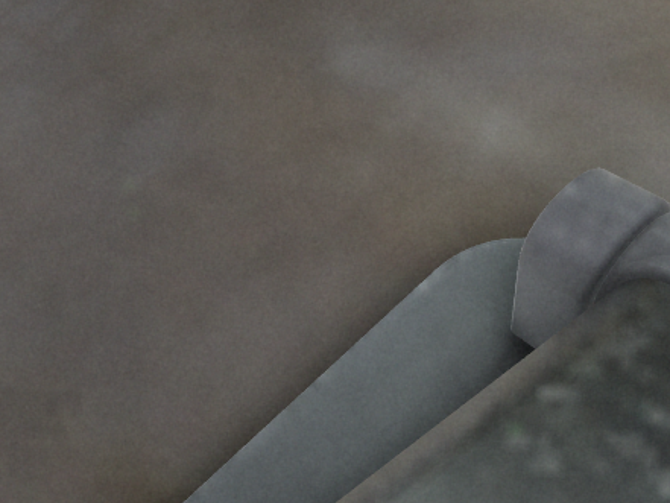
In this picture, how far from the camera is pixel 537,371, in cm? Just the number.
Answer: 5.5
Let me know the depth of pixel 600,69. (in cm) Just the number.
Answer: 11.7
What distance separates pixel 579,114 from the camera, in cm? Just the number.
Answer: 11.2
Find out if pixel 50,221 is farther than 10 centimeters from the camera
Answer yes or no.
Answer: yes
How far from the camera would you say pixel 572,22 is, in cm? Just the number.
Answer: 12.5
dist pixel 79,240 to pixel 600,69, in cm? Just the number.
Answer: 9.2
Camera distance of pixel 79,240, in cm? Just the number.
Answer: 11.8
